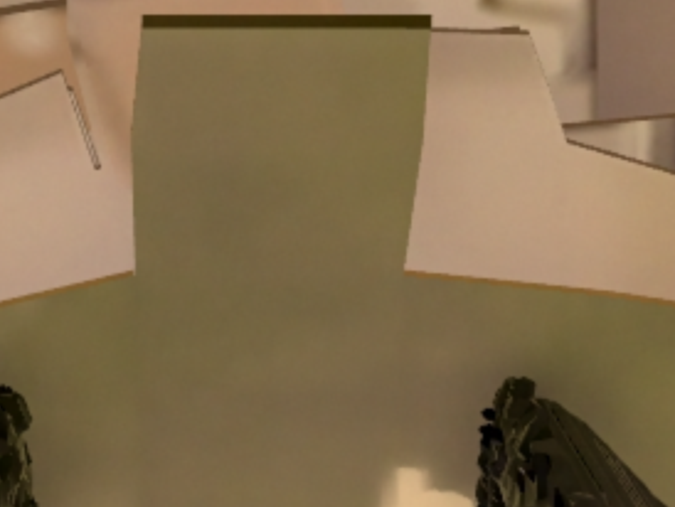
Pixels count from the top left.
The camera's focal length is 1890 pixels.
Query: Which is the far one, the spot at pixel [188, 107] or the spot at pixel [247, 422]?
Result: spot at pixel [247, 422]
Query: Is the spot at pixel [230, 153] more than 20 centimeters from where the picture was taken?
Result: no
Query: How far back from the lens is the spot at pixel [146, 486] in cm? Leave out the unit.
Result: 16.3
